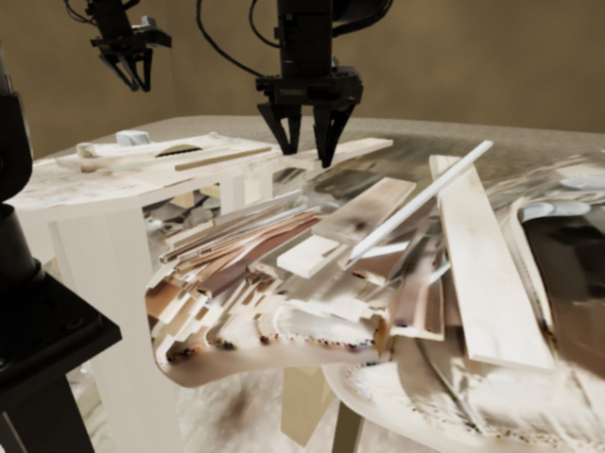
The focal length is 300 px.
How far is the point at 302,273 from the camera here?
303 mm

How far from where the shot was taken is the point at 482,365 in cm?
25.7

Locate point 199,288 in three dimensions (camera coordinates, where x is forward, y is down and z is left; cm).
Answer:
(38.4, 8.0, 13.2)

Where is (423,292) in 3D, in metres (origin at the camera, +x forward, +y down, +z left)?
(0.348, 0.077, -0.142)

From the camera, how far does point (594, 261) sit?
304mm

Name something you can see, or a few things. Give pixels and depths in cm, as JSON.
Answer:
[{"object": "brown thin wooden strip", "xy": [259, 150], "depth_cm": 79.4}, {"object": "wide brown wooden plank", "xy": [341, 225], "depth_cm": 38.2}, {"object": "reddish-brown strip", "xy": [216, 286], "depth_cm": 38.6}, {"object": "light plank", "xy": [476, 253], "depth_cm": 31.7}, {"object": "pale green thin strip", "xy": [198, 153], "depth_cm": 71.8}]

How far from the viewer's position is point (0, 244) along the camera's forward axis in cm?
20.3

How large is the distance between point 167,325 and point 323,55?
1.193ft

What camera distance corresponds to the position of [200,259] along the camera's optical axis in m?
0.430

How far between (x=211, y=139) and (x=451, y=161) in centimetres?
67.7

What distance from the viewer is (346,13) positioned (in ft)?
1.048

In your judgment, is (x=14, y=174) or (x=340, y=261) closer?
(x=14, y=174)

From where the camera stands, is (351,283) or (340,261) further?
(351,283)

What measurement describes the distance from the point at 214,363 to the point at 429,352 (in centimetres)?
23.9

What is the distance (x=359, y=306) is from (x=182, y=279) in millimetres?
262

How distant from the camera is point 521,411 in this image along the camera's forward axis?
22.2cm

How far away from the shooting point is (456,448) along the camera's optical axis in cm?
26.2

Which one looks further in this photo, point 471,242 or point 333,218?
point 333,218
